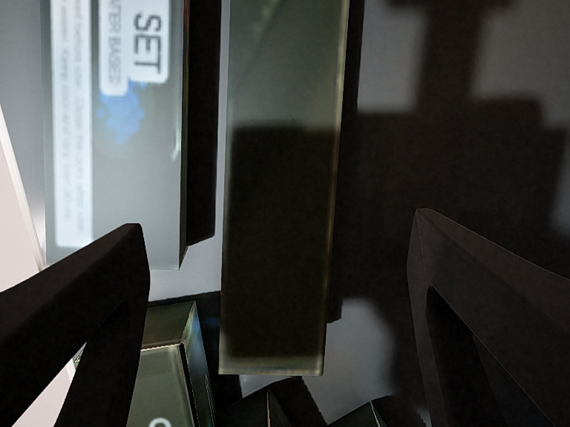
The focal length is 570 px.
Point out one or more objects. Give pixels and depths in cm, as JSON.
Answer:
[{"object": "long dark box", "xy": [290, 339], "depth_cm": 18.4}]

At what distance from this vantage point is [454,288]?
0.258ft

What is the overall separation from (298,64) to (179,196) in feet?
0.183

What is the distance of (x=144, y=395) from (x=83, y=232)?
5.7 cm

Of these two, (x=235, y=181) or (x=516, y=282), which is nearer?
(x=516, y=282)

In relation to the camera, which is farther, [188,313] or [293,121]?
[188,313]

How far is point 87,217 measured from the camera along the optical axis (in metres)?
0.180

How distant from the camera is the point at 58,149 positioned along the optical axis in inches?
6.91

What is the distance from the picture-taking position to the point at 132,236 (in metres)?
0.096

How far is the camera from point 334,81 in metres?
0.169

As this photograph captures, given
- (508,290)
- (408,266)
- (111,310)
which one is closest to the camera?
(508,290)

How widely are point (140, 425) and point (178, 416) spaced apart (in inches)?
0.51

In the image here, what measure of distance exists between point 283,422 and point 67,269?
0.546 ft

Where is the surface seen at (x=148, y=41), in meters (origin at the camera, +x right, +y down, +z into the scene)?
(-0.041, -0.052, 0.171)

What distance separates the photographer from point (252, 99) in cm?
16.9

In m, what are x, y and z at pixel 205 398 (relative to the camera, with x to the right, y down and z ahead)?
(-0.030, 0.069, 0.210)

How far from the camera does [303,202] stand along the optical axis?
0.577 feet

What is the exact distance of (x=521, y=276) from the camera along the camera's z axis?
65 millimetres
